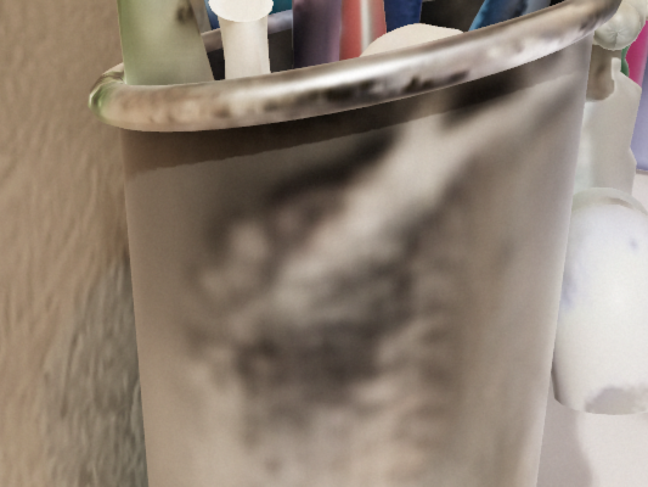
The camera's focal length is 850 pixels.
[request] Give me the depth of point 51,295.
Options: 8.0 cm | 27.3 cm | 4.4 cm | 14.8 cm
[reply] 14.8 cm
[request] Tell me how far into the scene point 387,169 sits, measured from the camera.
Options: 9.2 cm | 6.0 cm
[reply] 9.2 cm
[request] How far off is point 387,169 from point 51,295?
Options: 22.7 cm | 11.3 cm | 16.0 cm | 8.0 cm
[reply] 8.0 cm
